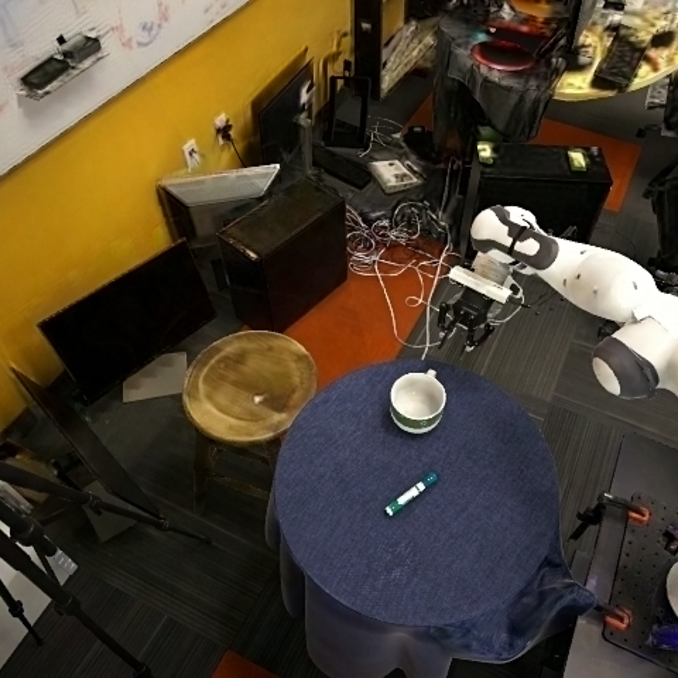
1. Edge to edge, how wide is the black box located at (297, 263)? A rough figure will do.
0.5 m
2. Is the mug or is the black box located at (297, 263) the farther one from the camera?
The black box
